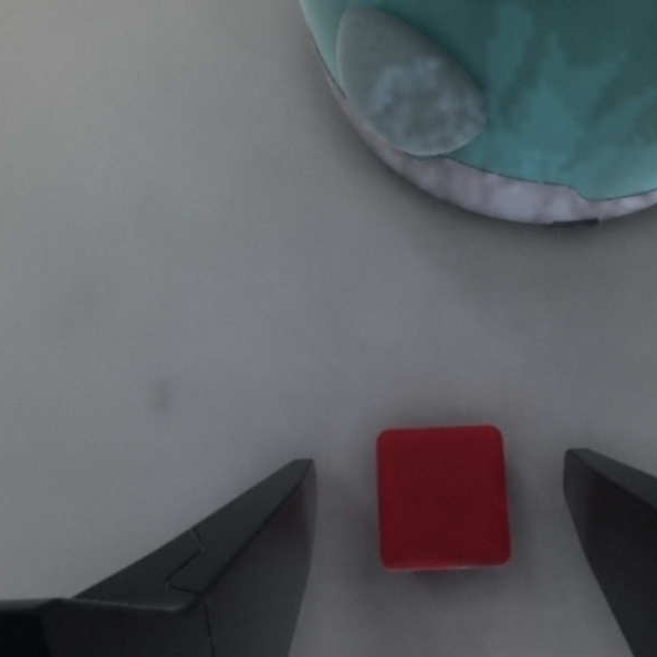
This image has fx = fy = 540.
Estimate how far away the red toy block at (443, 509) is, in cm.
10.0
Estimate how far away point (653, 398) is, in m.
0.130
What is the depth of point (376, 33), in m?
0.085
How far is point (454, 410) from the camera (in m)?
0.130
